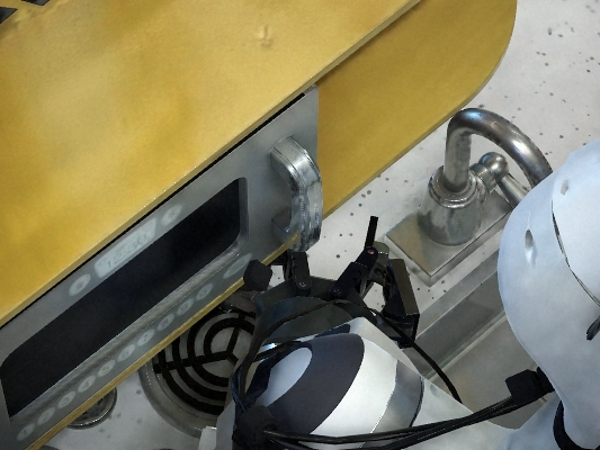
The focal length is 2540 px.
depth to the tap lever located at column 490, row 164 = 1.92 m
pixel column 80, row 368 range from camera = 1.59 m
distance from pixel column 198, row 338 to the faucet located at column 503, row 134 = 0.29 m
pixel column 180, row 118 vs the faucet located at column 503, row 134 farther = the faucet located at column 503, row 134
pixel column 214, row 33 depth value = 1.54 m
pixel column 281, row 199 camera depth = 1.62 m
nearer to lens (pixel column 260, row 36 / pixel column 198, row 338) = pixel column 260, row 36
